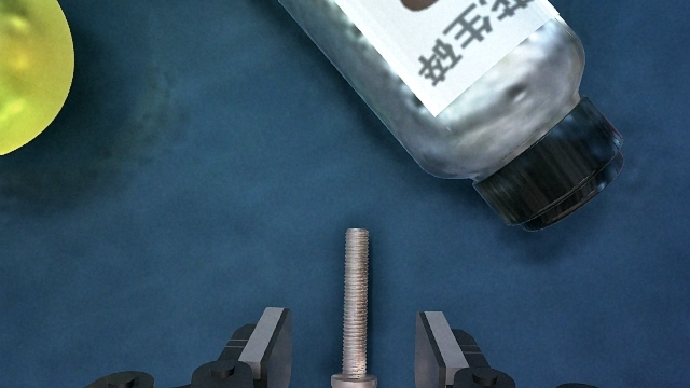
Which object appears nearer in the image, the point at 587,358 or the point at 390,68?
the point at 390,68

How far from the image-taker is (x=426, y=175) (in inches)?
7.18

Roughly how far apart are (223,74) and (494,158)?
9.9 cm

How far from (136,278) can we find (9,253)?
0.04m

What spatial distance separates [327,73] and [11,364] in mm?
148

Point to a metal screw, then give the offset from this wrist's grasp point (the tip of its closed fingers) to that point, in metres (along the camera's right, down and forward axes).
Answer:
(353, 322), offset (0.000, -0.002, 0.023)

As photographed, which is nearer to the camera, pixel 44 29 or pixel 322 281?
pixel 44 29

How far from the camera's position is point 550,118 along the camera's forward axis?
0.14 metres

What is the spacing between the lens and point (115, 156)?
185 millimetres

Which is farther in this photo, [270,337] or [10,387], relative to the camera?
[10,387]

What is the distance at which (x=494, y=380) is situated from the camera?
0.344ft

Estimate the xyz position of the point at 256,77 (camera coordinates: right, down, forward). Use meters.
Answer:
(-0.031, -0.041, 0.185)

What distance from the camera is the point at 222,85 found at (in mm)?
185

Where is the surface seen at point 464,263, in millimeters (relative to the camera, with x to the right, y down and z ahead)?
(41, 24, 181)

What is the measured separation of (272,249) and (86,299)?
0.07 m

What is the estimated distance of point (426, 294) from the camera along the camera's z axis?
181mm

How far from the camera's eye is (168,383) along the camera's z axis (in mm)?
181

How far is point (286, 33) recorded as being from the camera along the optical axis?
0.18 meters
